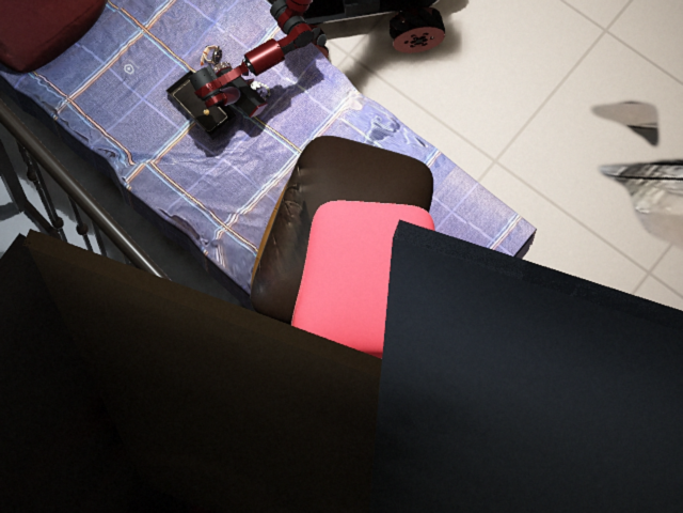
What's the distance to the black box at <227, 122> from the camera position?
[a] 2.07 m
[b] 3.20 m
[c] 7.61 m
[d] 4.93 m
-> [d]
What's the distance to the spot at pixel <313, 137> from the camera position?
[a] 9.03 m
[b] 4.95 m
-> [b]
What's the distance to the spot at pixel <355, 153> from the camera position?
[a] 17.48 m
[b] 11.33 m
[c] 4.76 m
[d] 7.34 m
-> [c]
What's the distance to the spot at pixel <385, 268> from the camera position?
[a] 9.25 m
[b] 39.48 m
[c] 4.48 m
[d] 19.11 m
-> [c]
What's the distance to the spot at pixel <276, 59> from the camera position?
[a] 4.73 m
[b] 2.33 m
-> [a]
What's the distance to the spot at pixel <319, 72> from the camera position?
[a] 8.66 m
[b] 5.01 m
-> [b]
